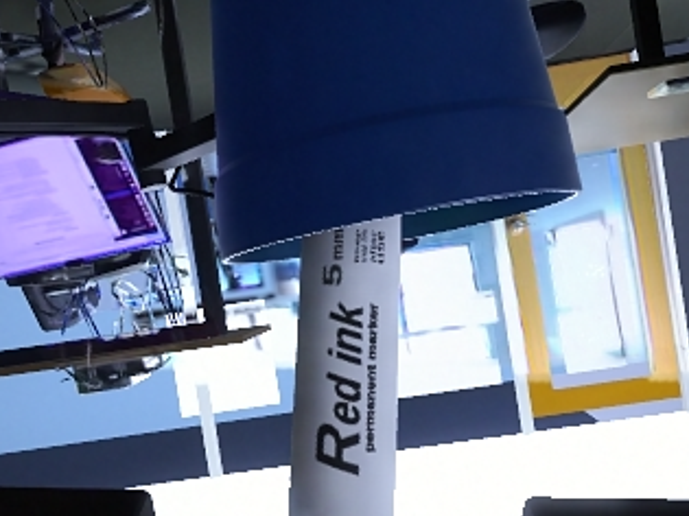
Operator: How far does the camera sit from the surface at column 132, row 138, in m? No need to be exact. Tell me briefly.
Robot: Estimated at 0.59 m.
Operator: Which is at less depth: the surface at column 495, row 99 or the surface at column 123, row 130? Answer in a sentence.
Robot: The surface at column 495, row 99 is in front.
Operator: dist the surface at column 123, row 130 to the surface at column 495, row 99, in m? No need to be exact. Answer in a sentence.
Robot: It's about 0.50 m.
Operator: The surface at column 132, row 138 to the surface at column 469, row 81, how far, in m? No need to be exact. Answer in a sentence.
Robot: It's about 0.50 m.
Operator: Find the depth of the surface at column 401, row 84. (in m) No need to be exact. Tell me briefly.
Robot: Around 0.12 m.
Operator: Tell me the distance from the viewpoint to the surface at column 414, row 99. (in m) No need to be exact. Tell me briefly.
Robot: Somewhere near 0.12 m.
Operator: how far away is the surface at column 469, row 81 from the camera in this shot
(in m) No need to be exact. Answer in a sentence.
Robot: The camera is 0.13 m from the surface at column 469, row 81.
Operator: how far is the surface at column 536, row 121 from the surface at column 414, row 99 in real life
(in m) No need to be exact. Answer in a sentence.
Robot: That's roughly 0.02 m.
